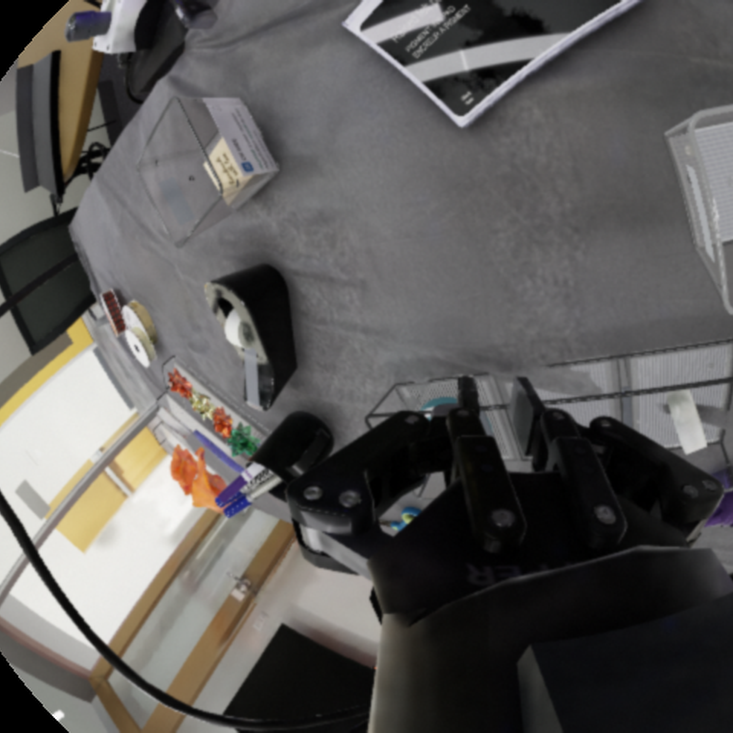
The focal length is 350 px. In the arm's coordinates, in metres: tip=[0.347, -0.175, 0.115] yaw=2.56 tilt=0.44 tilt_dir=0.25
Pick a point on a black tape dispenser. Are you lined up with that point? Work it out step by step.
Black tape dispenser: at (269, 374)
Going straight down, the gripper lands at: (520, 301)
Gap right in the picture ≈ -0.232 m
Gap up in the picture ≈ -0.113 m
Picture right, in the arm's axes = (cos(yaw), sin(yaw)) = (cos(2.56), sin(2.56)) = (-0.836, 0.549)
Picture up, in the arm's axes = (-sin(yaw), cos(yaw)) = (-0.549, -0.836)
Move = gap right * picture right + gap up * picture up = -0.232 * (-0.836, 0.549) + (-0.113) * (-0.549, -0.836) = (0.256, -0.033) m
Target = tip + move = (0.347, -0.175) + (0.256, -0.033) = (0.603, -0.208) m
Length of the move = sqrt(0.256^2 + (-0.033)^2) = 0.258 m
Lined up (within 0.02 m)? 0.258 >= 0.02, so no
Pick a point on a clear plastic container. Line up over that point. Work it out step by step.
Clear plastic container: at (203, 205)
Going straight down, the gripper lands at: (520, 301)
Gap right in the picture ≈ -0.290 m
Gap up in the picture ≈ 0.066 m
Picture right, in the arm's axes = (cos(yaw), sin(yaw)) = (cos(2.56), sin(2.56)) = (-0.836, 0.549)
Picture up, in the arm's axes = (-sin(yaw), cos(yaw)) = (-0.549, -0.836)
Move = gap right * picture right + gap up * picture up = -0.290 * (-0.836, 0.549) + 0.066 * (-0.549, -0.836) = (0.206, -0.214) m
Target = tip + move = (0.347, -0.175) + (0.206, -0.214) = (0.553, -0.389) m
Length of the move = sqrt(0.206^2 + (-0.214)^2) = 0.297 m
Lined up before the move (within 0.02 m)? 0.297 >= 0.02, so no
